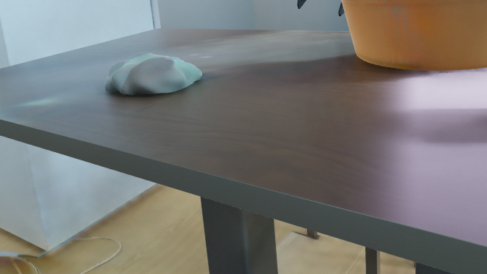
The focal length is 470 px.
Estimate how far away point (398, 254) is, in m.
0.283
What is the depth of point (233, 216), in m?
0.693
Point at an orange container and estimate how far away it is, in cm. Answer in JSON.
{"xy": [434, 14], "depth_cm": 54.1}
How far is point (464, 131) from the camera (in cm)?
39.6
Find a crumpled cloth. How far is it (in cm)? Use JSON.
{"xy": [139, 80], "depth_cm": 59.8}
